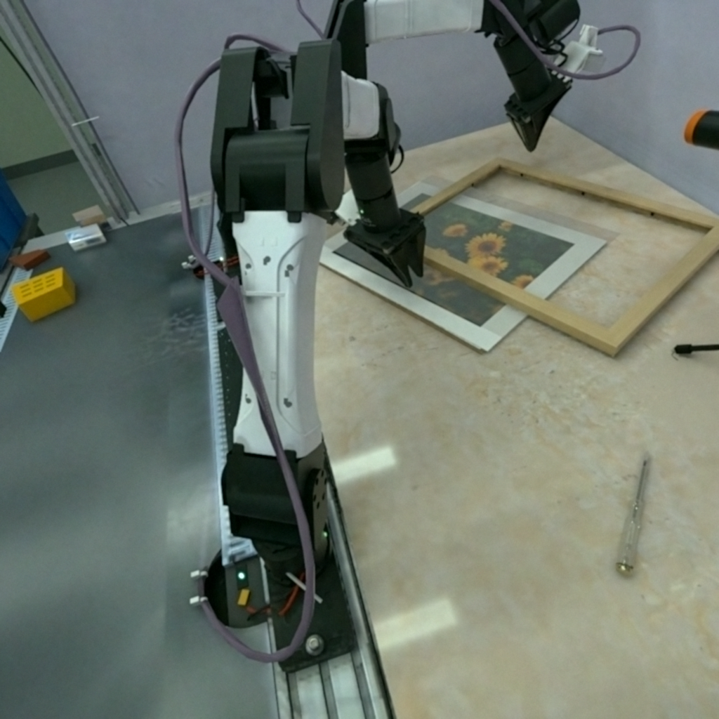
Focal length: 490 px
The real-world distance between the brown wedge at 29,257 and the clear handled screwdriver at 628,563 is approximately 116.6 cm.
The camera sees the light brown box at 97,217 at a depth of 105.6 cm.
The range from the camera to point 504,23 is 71.7 cm.
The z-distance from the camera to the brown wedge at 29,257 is 101.4 cm.
